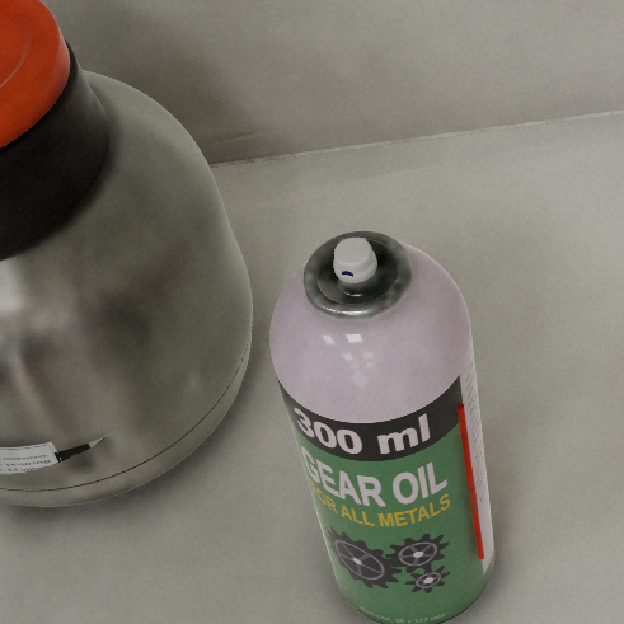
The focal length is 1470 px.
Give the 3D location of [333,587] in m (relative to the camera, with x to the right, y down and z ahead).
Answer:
(0.009, 0.108, 0.570)

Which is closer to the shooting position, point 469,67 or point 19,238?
point 19,238

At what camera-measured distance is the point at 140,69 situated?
0.679m

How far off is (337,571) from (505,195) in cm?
21.9

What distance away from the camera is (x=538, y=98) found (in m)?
0.699

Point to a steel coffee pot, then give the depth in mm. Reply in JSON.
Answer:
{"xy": [48, 247], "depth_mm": 533}

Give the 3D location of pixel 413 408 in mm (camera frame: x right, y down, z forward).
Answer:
(31, 29, 443)

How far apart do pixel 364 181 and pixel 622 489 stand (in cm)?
20.7

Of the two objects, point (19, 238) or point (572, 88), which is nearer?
point (19, 238)

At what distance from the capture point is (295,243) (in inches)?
27.06

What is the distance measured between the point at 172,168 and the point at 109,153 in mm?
26

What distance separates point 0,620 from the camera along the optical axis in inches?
22.97

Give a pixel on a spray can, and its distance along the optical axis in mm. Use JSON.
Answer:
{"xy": [414, 478], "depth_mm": 472}

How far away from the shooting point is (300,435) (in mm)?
474

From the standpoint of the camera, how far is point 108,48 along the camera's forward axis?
26.37 inches

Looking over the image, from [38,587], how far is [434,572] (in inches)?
6.77

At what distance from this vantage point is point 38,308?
0.532m

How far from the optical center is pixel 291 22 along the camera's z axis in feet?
2.168

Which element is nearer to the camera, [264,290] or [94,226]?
[94,226]
